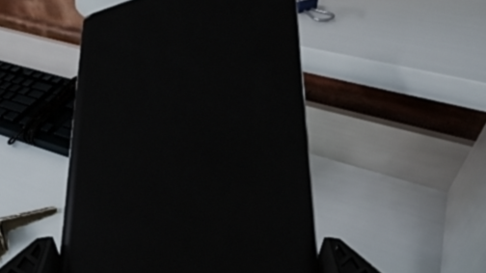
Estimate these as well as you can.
- Euclidean distance to the blue binder clip from fingertips: 22.6 cm
